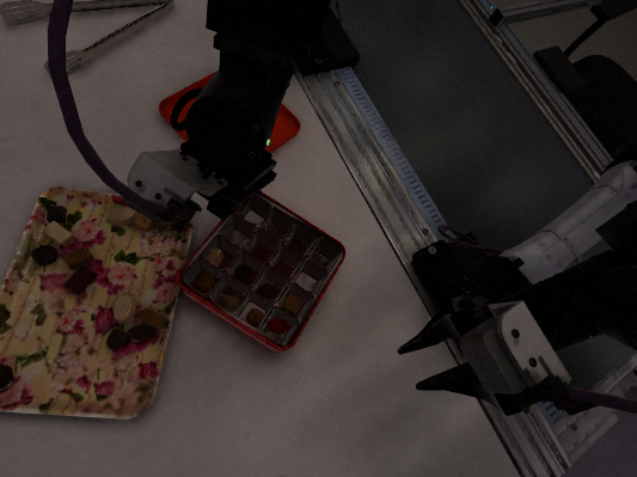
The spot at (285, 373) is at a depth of 50.8cm.
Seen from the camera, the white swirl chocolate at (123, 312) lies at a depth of 47.1cm.
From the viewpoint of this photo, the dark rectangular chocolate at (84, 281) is 47.4cm away.
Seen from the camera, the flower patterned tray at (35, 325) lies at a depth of 45.4cm.
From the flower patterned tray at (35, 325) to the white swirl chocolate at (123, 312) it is 10.9cm.
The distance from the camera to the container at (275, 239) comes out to 52.9cm.
